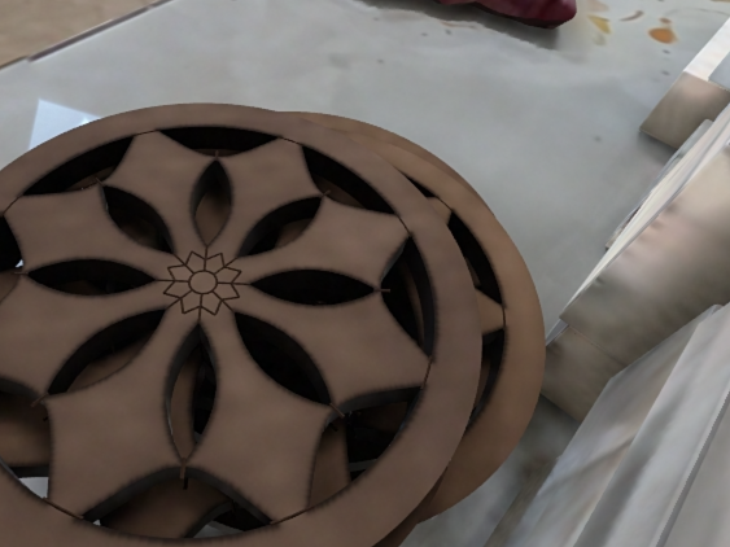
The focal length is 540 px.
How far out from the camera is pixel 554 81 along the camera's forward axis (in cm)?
32.1

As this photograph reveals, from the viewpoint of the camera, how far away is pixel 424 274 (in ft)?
0.473

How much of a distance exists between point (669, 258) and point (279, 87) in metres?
0.200

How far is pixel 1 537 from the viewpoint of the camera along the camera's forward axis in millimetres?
88

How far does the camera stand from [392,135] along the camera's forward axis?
0.700 feet

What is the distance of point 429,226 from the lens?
5.99 inches

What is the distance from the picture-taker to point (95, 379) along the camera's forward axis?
11.7 centimetres

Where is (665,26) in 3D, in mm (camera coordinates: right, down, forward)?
(183, -155, 376)

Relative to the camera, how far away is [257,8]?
0.315 m

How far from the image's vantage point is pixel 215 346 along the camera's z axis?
0.389 ft

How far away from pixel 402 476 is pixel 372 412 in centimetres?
2.7

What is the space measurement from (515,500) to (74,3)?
0.330 metres

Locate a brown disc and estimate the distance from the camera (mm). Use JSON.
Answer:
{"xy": [266, 462], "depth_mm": 107}

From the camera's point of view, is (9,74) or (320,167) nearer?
(320,167)

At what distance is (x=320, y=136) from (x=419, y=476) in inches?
3.96

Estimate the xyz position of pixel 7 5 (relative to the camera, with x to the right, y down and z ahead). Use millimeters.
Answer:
(-204, -152, 276)

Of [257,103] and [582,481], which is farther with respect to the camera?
[257,103]

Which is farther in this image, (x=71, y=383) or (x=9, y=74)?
(x=9, y=74)
